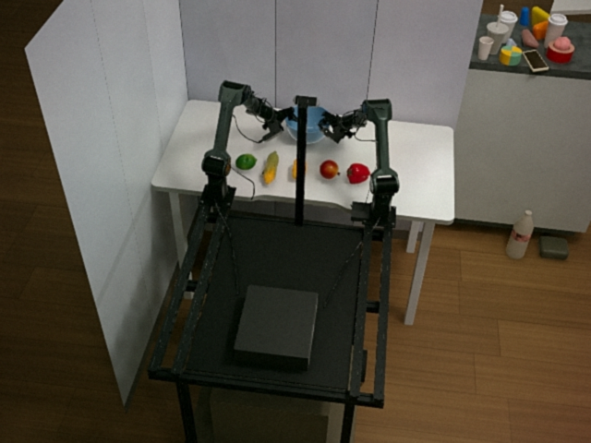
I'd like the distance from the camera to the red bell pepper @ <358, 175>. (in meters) 2.80 meters
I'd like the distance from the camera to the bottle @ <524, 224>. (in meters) 3.44 meters
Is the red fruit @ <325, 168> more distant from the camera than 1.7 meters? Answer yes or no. yes
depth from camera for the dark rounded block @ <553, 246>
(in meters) 3.58 meters
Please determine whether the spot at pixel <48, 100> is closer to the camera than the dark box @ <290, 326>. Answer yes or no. yes
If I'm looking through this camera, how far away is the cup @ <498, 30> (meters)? 2.92 meters
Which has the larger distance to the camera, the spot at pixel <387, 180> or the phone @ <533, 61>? the phone @ <533, 61>
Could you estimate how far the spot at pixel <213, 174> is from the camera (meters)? 2.61 meters
